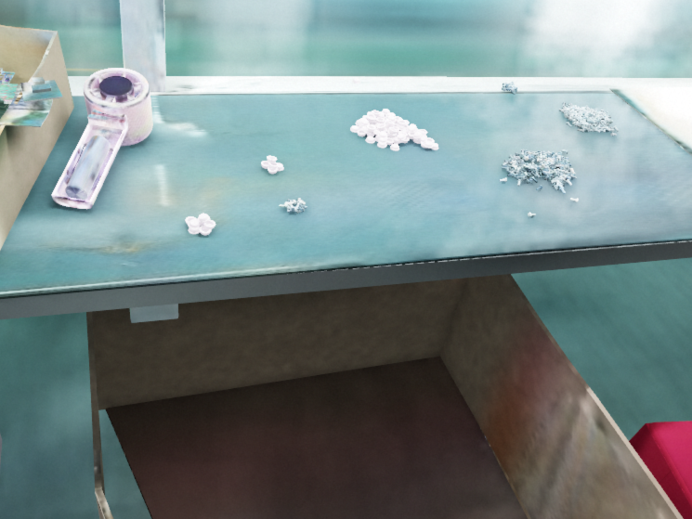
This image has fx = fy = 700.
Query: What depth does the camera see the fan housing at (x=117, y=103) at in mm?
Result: I'd say 646 mm.
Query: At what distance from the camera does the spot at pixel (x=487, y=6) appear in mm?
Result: 1154 mm from the camera.
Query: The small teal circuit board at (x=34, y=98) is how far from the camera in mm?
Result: The camera is 551 mm from the small teal circuit board at (x=34, y=98).
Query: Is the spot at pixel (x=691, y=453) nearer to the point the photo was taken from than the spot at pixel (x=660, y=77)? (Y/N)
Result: Y
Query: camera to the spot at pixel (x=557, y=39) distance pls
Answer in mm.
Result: The spot at pixel (x=557, y=39) sits about 1090 mm away.
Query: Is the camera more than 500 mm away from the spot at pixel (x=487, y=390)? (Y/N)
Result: Y
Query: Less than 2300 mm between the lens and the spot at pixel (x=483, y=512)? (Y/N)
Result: Y
